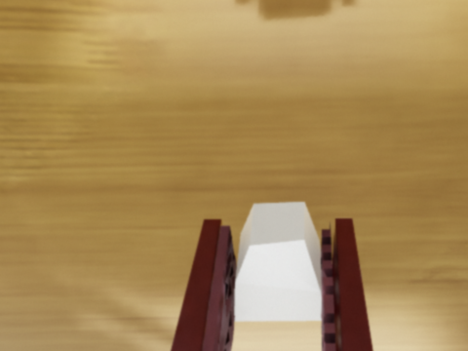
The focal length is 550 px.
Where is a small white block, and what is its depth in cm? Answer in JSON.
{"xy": [279, 246], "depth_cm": 11.1}
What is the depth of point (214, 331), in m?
0.102
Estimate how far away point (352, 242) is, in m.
0.116
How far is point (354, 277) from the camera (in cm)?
11.0
